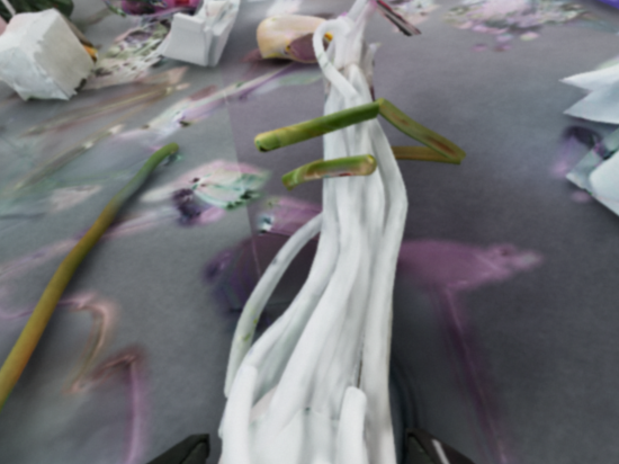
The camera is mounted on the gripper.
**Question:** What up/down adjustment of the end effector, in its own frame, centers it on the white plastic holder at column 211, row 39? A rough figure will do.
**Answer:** The gripper's vertical error to the white plastic holder at column 211, row 39, expressed in its own frame, is 8in up.

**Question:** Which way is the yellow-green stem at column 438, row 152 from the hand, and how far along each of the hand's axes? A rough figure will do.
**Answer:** In the tool frame, the yellow-green stem at column 438, row 152 is offset from the fingertips by 2in to the right, 3in up and 3in forward.

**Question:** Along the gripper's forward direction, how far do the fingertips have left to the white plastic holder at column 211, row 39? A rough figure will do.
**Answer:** The approach-axis offset between the TCP and the white plastic holder at column 211, row 39 is 8in.

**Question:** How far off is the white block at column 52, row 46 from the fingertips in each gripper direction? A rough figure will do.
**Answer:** The hand-frame displacement from the fingertips to the white block at column 52, row 46 is 8in to the left, 7in up and 6in forward.

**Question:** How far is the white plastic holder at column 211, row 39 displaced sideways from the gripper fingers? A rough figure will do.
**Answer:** Relative to the jaws, the side-to-side position of the white plastic holder at column 211, row 39 is 4in to the left.

